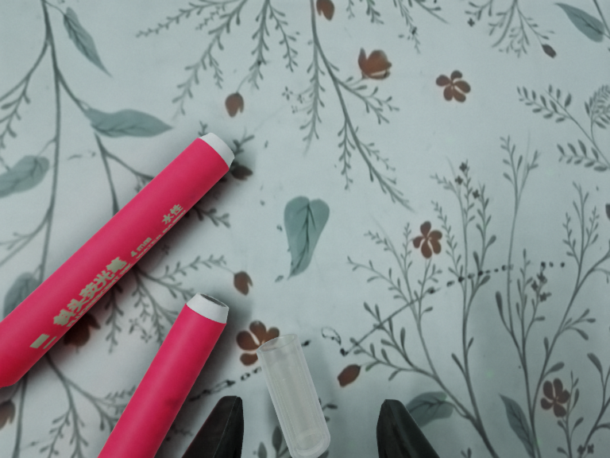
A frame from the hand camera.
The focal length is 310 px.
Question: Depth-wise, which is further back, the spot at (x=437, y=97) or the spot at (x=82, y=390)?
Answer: the spot at (x=437, y=97)

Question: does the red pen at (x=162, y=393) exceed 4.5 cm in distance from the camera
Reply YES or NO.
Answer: YES

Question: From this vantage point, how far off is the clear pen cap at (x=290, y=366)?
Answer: 10.0 cm

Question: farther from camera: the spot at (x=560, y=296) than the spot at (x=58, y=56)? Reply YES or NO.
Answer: YES

